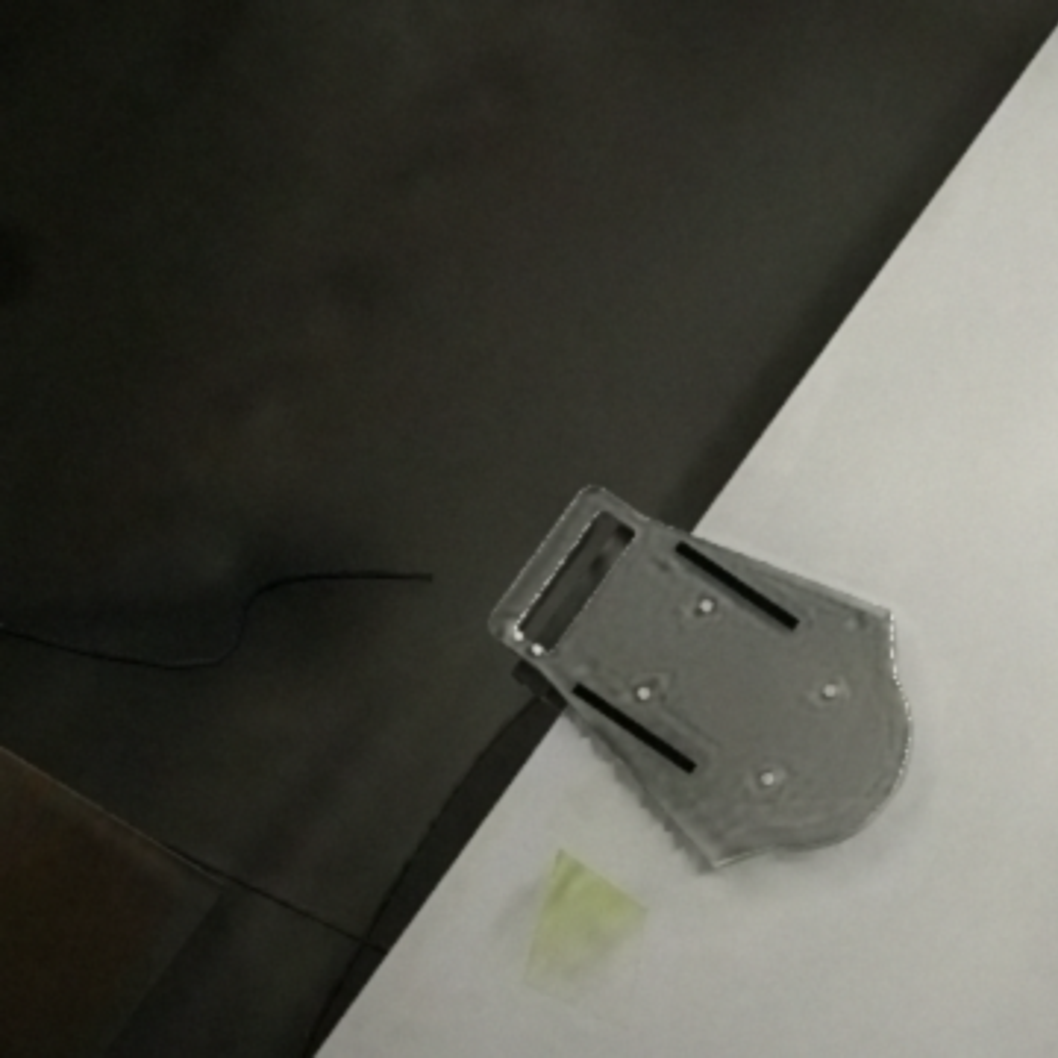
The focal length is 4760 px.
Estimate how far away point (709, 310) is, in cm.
388.1
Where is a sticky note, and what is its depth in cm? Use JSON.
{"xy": [606, 962], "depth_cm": 301.2}
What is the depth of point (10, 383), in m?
3.933
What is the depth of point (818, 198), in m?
3.893
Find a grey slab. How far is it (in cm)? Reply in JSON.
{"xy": [692, 712], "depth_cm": 302.2}
